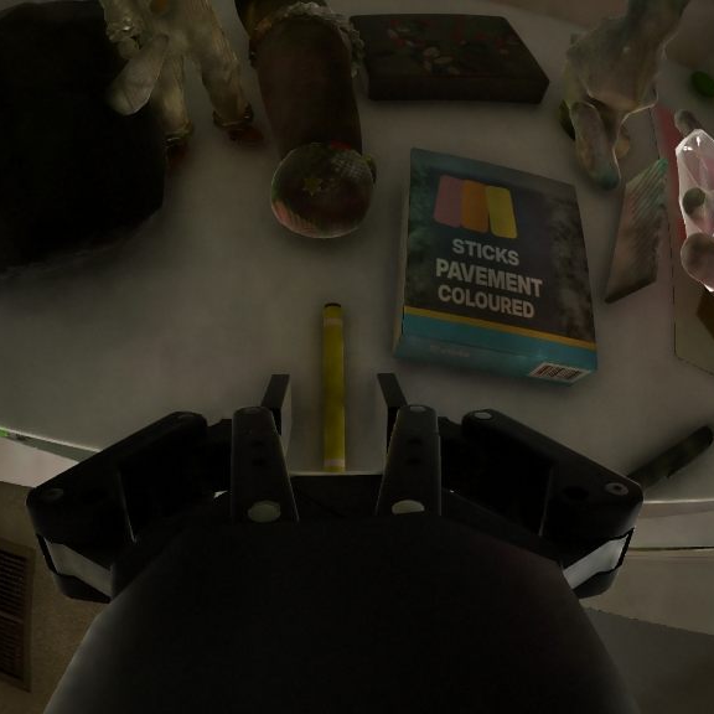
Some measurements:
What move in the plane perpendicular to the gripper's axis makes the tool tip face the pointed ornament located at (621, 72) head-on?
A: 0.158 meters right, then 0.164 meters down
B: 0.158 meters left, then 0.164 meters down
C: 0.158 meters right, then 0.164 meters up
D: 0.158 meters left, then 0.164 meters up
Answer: C
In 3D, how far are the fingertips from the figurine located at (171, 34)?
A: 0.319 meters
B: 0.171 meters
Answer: B
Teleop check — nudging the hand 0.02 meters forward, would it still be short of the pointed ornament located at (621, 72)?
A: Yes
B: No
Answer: A
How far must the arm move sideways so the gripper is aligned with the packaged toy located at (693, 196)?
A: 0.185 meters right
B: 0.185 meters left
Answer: A
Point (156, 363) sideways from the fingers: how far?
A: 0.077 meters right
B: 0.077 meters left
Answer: B
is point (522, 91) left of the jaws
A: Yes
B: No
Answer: B
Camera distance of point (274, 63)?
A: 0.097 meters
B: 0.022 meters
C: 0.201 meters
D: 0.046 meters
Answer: C
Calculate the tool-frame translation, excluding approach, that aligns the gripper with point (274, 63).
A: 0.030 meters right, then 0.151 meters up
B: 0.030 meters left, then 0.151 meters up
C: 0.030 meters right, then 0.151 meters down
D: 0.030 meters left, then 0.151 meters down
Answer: B
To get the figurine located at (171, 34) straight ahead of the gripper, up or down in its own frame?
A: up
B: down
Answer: A
